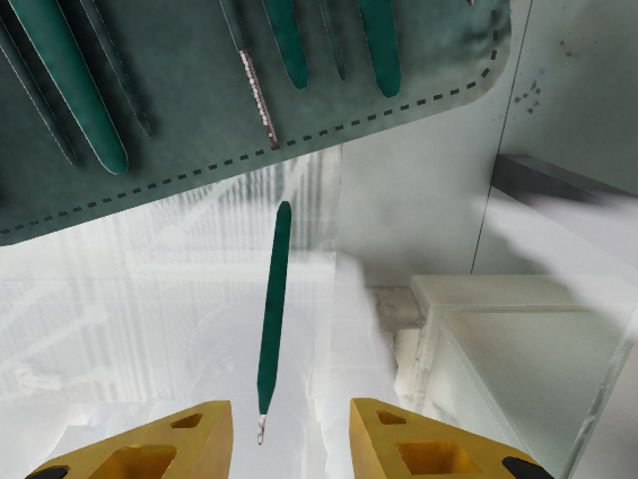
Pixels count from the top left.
Comparing point x=382, y=24 and point x=260, y=355, the more distant object is point x=260, y=355.
The distance between the camera and the thin dark pick at x=49, y=119 comes out to 0.081 m.
The actual distance between point x=269, y=284 and the thin dark pick at x=49, y=119 is close to 0.061 m.
